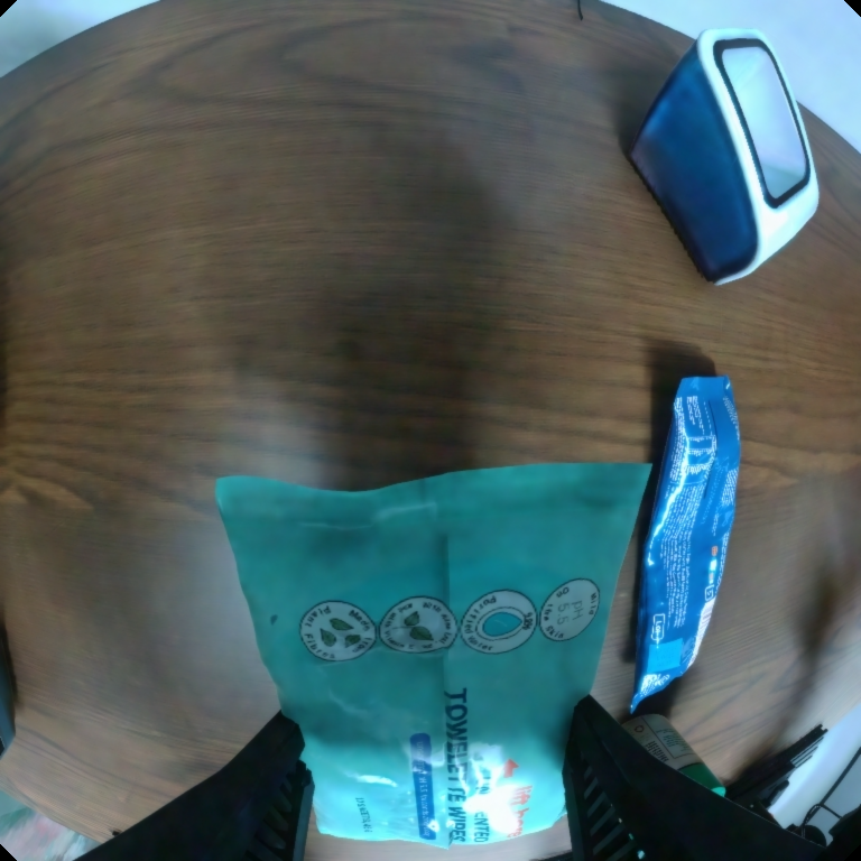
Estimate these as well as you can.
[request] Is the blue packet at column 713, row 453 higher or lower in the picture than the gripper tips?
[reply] Higher
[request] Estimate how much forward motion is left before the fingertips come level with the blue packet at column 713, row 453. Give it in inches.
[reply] 3.7 in
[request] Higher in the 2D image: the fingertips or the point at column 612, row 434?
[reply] The point at column 612, row 434
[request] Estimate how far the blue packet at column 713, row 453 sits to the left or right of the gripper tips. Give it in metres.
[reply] Right: 0.134 m
